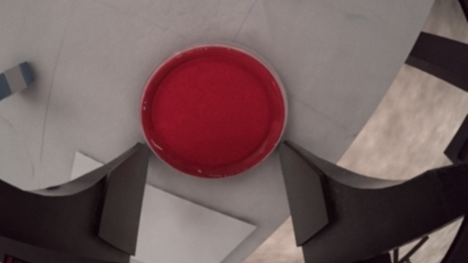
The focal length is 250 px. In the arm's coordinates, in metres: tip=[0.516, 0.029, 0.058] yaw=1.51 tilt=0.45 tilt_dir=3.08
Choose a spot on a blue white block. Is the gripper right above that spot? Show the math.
Blue white block: at (28, 72)
Where the gripper would land: (212, 138)
Error right in the picture ≈ -0.116 m
Error up in the picture ≈ 0.050 m
Picture right, in the arm's axes = (cos(yaw), sin(yaw)) = (cos(1.51), sin(1.51)) = (0.061, 0.998)
Picture up, in the arm's axes = (-sin(yaw), cos(yaw)) = (-0.998, 0.061)
Move = error right · picture right + error up · picture up = -0.116 · (0.061, 0.998) + 0.050 · (-0.998, 0.061) = (-0.057, -0.113) m
Goal = tip + move = (0.516, 0.029) + (-0.057, -0.113) = (0.459, -0.084) m
Length of the move = √((-0.057)² + (-0.113)²) = 0.127 m
Lined up (within 0.02 m)? 0.127 ≥ 0.02, so no
